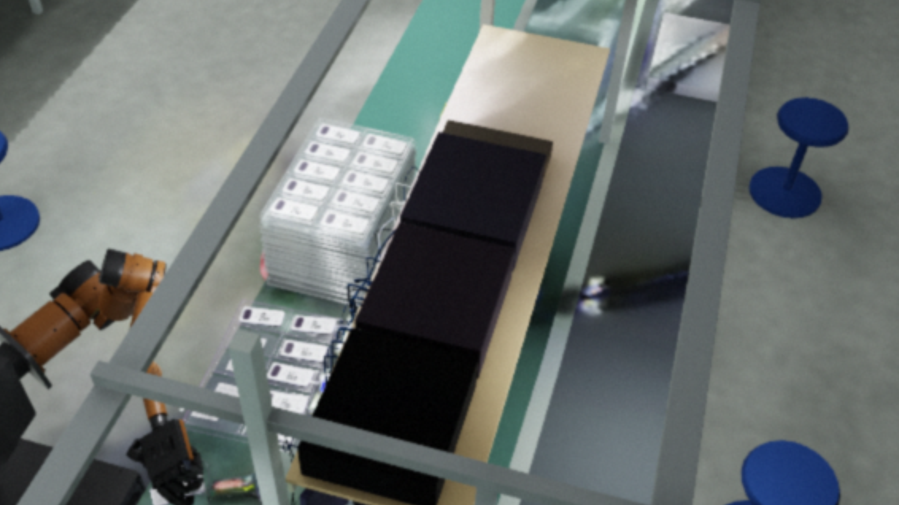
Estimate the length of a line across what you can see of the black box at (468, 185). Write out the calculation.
Real span ≈ 35.2 cm
Opposite edges: (422, 166), (531, 212)
Span in the image = √((531 − 422)² + (212 − 166)²) = 118 px
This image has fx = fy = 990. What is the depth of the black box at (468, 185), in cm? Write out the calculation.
Depth = focal length × real span ÷ span in the image = 990 × 35.2 ÷ 118 = 295.3 cm
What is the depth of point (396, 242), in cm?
268.9
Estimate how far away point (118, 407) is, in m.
2.131
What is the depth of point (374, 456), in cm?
205.2
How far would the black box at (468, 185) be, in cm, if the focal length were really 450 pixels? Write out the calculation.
Depth = focal length × real span ÷ span in the image = 450 × 35.2 ÷ 118 = 134.2 cm
